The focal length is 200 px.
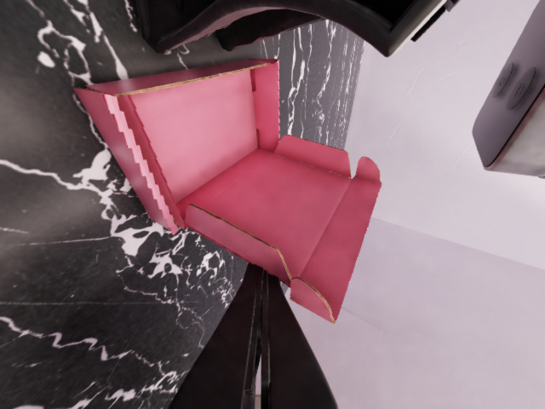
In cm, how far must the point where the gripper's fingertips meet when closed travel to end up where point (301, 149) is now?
11.3

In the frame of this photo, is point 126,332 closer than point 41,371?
No

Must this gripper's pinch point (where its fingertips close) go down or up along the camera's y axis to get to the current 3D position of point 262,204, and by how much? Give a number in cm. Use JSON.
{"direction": "up", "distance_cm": 4.3}

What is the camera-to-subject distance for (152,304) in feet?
0.535

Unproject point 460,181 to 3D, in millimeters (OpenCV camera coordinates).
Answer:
(551, -69, 594)

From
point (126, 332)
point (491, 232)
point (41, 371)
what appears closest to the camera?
point (41, 371)

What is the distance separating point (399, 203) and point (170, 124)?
78.8 centimetres

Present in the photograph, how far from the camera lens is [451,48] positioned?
1.478ft

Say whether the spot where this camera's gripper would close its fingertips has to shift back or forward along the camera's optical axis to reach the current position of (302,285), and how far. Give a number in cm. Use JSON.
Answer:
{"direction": "back", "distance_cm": 4.7}

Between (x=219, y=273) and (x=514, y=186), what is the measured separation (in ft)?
2.571

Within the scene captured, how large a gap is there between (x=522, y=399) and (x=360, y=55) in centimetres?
79.4

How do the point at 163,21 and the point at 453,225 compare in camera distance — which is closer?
the point at 163,21

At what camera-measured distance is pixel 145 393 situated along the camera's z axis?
0.620ft

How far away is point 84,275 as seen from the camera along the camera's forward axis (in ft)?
0.375

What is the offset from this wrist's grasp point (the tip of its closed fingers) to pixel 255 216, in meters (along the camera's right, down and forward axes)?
(-0.005, -0.035, 0.007)

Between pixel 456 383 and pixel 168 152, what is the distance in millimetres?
678

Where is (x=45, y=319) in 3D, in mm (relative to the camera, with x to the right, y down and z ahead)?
(-117, 59, 105)

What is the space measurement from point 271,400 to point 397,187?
2.519ft

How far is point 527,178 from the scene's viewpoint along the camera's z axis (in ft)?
1.707

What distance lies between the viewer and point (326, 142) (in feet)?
1.482

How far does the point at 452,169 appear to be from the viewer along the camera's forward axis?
0.587 meters

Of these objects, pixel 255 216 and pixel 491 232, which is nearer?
pixel 255 216

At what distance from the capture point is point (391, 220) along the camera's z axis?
775 millimetres

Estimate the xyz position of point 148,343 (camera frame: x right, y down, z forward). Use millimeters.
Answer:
(-106, 119, 173)

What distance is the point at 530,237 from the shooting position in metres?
0.584

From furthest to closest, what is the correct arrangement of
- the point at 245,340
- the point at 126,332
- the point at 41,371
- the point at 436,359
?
the point at 436,359 → the point at 126,332 → the point at 41,371 → the point at 245,340

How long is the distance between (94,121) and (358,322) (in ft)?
2.050
